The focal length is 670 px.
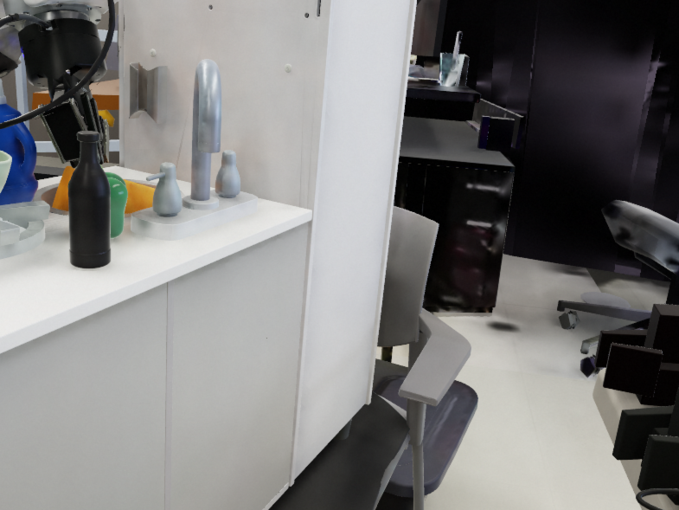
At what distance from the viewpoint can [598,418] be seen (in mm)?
2061

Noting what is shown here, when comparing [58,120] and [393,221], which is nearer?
[58,120]

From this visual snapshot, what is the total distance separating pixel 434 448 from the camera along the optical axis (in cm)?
136.9

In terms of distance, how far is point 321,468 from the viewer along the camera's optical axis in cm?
102.1

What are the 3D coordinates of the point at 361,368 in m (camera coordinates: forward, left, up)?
(1.054, -0.035, -0.175)

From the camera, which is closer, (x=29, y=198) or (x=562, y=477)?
(x=29, y=198)

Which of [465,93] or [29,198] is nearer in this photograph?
[29,198]

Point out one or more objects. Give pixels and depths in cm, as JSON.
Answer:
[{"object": "dark bottle", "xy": [85, 253], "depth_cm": 53.1}, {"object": "tap knob", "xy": [163, 205], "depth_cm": 63.0}, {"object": "tap spout", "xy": [208, 121], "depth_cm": 57.3}, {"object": "white panel", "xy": [121, 135], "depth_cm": 88.0}]

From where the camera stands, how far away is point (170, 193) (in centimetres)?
63.0

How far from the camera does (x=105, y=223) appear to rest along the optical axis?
1.750 feet

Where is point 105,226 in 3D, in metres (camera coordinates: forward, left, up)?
(0.534, 0.186, 0.023)

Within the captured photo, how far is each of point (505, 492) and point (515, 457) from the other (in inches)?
6.23

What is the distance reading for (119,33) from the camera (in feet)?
2.753

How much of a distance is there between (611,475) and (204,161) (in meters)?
1.565

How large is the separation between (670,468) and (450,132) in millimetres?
1482

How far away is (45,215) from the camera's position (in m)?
0.606

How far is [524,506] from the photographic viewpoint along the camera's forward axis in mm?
1662

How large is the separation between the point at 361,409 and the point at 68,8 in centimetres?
79.3
